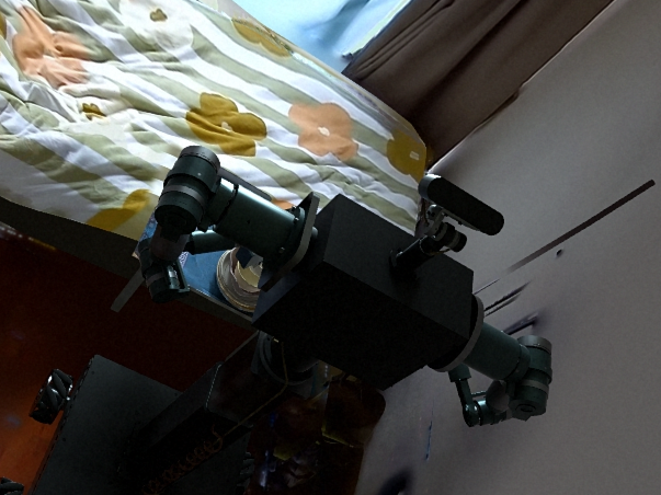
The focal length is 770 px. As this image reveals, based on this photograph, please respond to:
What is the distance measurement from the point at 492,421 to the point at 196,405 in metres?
0.71

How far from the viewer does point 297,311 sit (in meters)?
1.40

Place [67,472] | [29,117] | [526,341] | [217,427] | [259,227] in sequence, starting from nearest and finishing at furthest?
[259,227], [526,341], [217,427], [67,472], [29,117]

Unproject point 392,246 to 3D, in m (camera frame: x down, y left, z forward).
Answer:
(-0.001, -0.112, 1.380)

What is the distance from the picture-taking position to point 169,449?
198.2 cm

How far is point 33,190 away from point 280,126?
932mm

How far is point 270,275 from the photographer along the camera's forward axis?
4.431 feet

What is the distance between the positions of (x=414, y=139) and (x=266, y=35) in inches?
29.26

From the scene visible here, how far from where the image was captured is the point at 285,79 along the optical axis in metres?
2.95

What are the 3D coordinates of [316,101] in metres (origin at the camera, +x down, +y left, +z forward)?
(-0.568, 0.055, 2.981)

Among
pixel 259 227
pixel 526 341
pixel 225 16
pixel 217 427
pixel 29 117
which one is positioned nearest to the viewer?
pixel 259 227

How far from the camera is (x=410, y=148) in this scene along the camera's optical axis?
317.6 cm

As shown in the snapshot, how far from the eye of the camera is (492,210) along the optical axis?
128.4 centimetres

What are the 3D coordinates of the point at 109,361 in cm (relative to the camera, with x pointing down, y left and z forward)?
(34.4, 66.4, 229.8)

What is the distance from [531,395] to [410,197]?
161.5 centimetres

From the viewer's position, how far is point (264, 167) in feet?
8.82

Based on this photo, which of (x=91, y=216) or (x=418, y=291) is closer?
(x=418, y=291)

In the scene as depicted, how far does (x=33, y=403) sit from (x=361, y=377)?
1.29 metres

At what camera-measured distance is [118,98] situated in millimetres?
2503

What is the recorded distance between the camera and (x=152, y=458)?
204.3 centimetres

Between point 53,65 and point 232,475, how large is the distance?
140.8cm

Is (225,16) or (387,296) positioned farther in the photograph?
(225,16)
